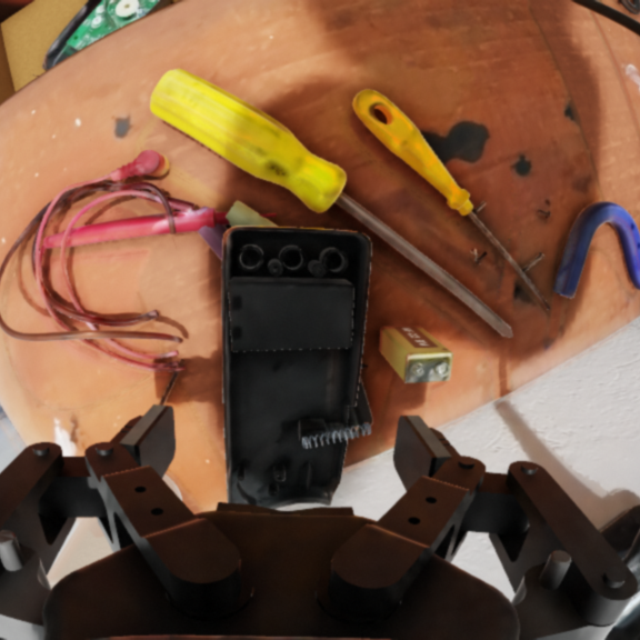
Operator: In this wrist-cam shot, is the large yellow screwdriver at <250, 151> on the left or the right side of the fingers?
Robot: Left for the large yellow screwdriver at <250, 151>.
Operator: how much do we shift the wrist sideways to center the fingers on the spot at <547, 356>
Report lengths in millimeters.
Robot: Probably 183 millimeters to the right.
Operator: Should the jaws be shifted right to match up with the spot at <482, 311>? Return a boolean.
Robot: True
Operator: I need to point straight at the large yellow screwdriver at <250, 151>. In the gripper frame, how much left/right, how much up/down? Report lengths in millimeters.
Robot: The alignment correction needed for the large yellow screwdriver at <250, 151> in the end effector's frame is 16 millimeters to the left and 115 millimeters up.
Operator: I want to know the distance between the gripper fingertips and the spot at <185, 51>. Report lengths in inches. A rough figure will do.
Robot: The fingertips are 8 inches from the spot at <185, 51>.
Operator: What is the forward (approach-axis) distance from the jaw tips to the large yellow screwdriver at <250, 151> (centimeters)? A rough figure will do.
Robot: 3 centimeters in the pointing direction.
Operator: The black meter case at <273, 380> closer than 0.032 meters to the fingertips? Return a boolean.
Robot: False
